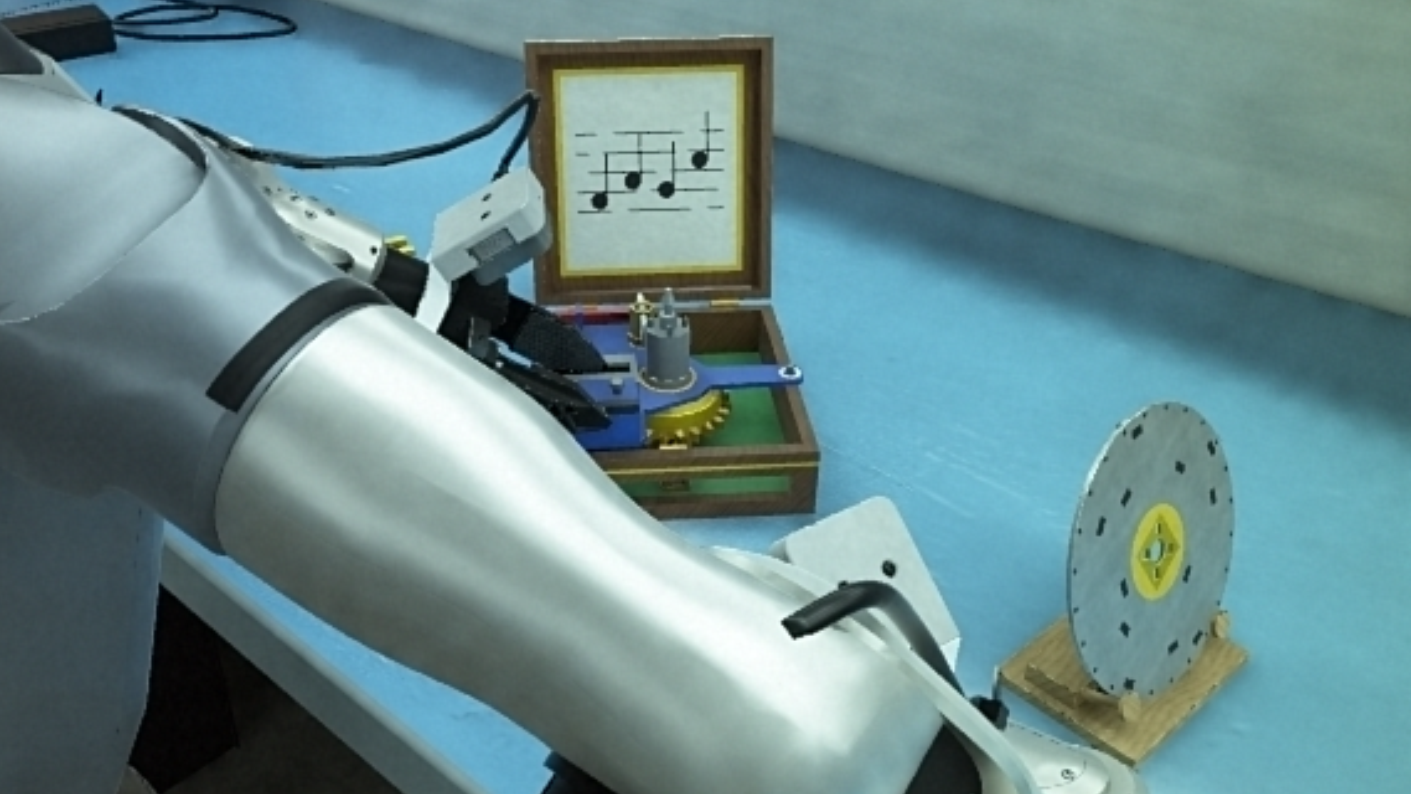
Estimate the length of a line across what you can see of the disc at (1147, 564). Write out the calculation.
Physical span ~ 12.7 cm
Opposite edges: (1130, 691), (1171, 401)
Span in pixels = sqrt((1171 - 1130)**2 + (691 - 401)**2) = 293 px
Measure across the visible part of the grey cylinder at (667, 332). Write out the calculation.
Physical span ~ 5.8 cm
Opposite edges: (667, 288), (667, 388)
Span in pixels = 388 - 288 = 100 px
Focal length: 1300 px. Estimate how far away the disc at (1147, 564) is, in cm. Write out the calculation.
Depth = focal length * physical span / span in pixels = 1300 * 12.7 / 293 = 56.3 cm
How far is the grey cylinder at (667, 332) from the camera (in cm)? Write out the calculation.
Depth = focal length * physical span / span in pixels = 1300 * 5.8 / 100 = 75.4 cm
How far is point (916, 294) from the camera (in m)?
0.927
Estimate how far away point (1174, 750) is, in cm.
57.0
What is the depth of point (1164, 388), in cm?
82.0
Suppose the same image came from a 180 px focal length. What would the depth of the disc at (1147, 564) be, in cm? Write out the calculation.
Depth = focal length * physical span / span in pixels = 180 * 12.7 / 293 = 7.8 cm
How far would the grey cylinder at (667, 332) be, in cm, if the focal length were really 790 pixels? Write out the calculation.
Depth = focal length * physical span / span in pixels = 790 * 5.8 / 100 = 45.8 cm
